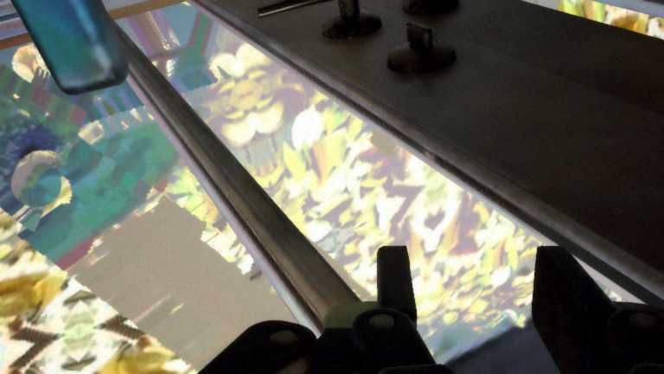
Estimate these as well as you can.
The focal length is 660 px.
Q: Does the spot at pixel (53, 5) appear on the right-hand side relative to the gripper?
A: no
Q: Does the spot at pixel (91, 44) appear on the right-hand side relative to the gripper?
A: no
Q: Does the spot at pixel (74, 8) appear on the right-hand side relative to the gripper?
A: no
